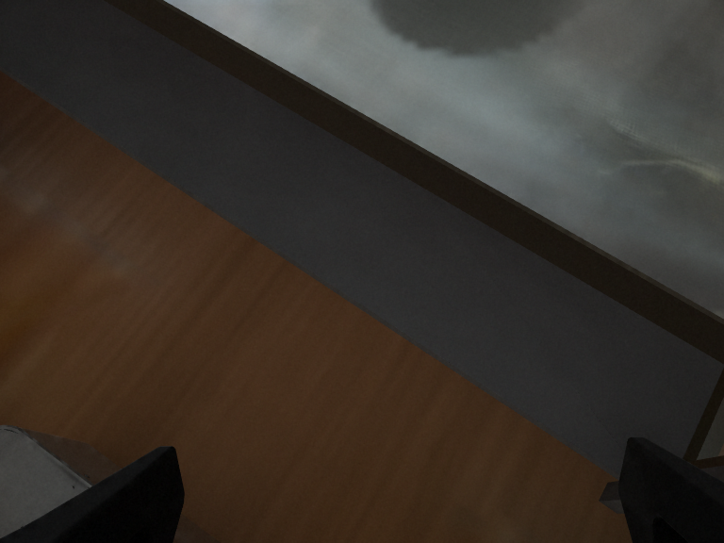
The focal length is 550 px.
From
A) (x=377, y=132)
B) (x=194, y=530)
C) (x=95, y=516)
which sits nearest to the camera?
(x=95, y=516)

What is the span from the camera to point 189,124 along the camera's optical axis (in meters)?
1.09

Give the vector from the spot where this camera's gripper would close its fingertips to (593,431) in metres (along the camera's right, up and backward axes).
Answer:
(0.345, -0.204, -0.706)

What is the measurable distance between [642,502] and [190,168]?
1045 millimetres

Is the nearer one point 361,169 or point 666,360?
point 666,360

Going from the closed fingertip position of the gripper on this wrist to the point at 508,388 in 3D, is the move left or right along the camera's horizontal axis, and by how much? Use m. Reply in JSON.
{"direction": "right", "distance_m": 0.222}

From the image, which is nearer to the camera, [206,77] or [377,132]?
[377,132]

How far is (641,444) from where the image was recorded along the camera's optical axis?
0.10m

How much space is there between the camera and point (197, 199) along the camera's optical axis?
1041 mm

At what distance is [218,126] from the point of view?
1.08 metres

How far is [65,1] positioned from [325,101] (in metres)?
1.14

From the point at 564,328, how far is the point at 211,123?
751 mm

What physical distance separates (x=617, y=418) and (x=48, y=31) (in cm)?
131.9

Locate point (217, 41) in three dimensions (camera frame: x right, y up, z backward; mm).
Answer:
(-104, 167, -414)

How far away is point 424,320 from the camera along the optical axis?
90.4cm

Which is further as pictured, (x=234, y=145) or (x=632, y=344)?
(x=234, y=145)

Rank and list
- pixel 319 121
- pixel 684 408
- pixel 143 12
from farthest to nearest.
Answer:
pixel 684 408 → pixel 143 12 → pixel 319 121

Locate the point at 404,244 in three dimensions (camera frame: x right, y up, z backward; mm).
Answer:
(76, 47, -962)

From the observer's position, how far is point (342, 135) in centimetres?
40.6

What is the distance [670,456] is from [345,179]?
0.95m

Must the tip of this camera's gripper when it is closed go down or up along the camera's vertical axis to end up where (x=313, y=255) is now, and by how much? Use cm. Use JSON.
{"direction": "up", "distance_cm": 6.7}

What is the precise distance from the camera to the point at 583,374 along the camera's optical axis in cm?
85.2

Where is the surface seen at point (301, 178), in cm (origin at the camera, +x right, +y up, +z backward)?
(-11.0, 17.0, -102.8)

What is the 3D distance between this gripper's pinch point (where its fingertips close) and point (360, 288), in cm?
82.3

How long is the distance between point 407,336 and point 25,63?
94.9cm

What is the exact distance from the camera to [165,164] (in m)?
1.06

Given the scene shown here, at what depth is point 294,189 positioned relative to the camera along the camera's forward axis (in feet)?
3.35
